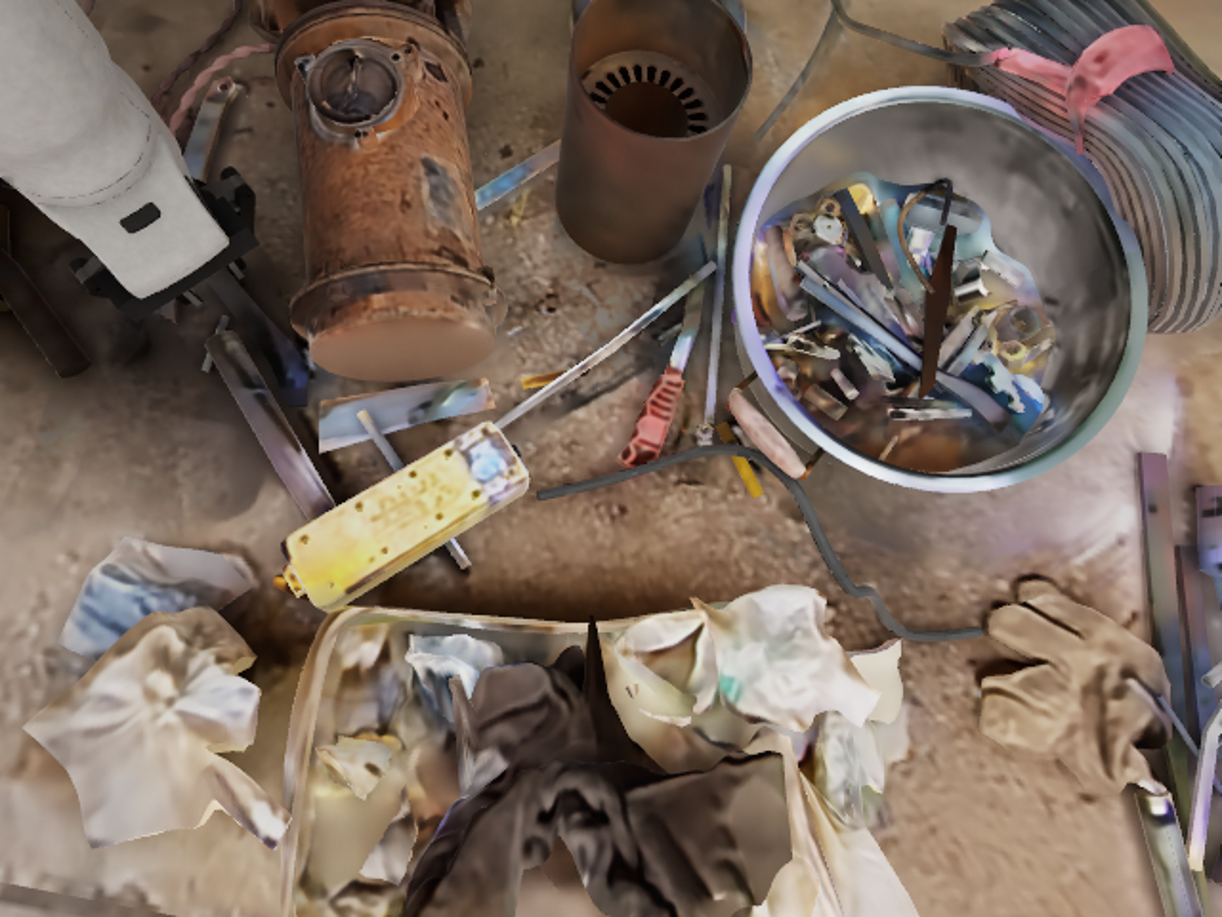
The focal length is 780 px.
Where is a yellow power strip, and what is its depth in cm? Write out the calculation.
Location: (344, 560)
Endpoints: (289, 586), (518, 449)
Span in pixels = √((518 − 289)² + (586 − 449)²) = 267 px
Actual span ≈ 19.4 cm
Depth = focal length × actual span ÷ span in pixels = 780 × 19.4 ÷ 267 = 56.7 cm
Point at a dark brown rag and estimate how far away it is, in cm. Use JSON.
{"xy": [571, 738], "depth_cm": 51.8}
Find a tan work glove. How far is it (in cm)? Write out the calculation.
Location: (1106, 690)
Endpoints: (1072, 773), (1083, 605)
Span in pixels = √((1083 − 1072)² + (773 − 605)²) = 168 px
Actual span ≈ 14.2 cm
Depth = focal length × actual span ÷ span in pixels = 780 × 14.2 ÷ 168 = 65.9 cm
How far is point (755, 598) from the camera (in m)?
0.507
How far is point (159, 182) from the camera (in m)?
0.444
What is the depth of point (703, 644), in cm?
53.3
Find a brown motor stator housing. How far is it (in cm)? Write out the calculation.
Location: (629, 102)
Endpoints: (563, 120), (727, 138)
Span in pixels = √((727 − 563)² + (138 − 120)²) = 165 px
Actual span ≈ 12.3 cm
Depth = focal length × actual span ÷ span in pixels = 780 × 12.3 ÷ 165 = 58.1 cm
